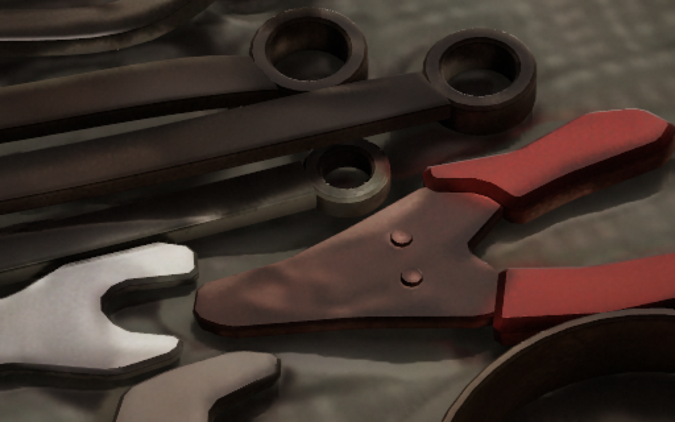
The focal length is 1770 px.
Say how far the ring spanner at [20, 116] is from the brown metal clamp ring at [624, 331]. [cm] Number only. 17.0
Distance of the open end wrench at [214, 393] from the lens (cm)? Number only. 42.9
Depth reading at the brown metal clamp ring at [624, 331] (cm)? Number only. 42.0
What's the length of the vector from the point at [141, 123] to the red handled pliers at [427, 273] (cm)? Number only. 9.9
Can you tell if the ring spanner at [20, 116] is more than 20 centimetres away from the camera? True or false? true
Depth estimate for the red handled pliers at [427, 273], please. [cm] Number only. 45.1
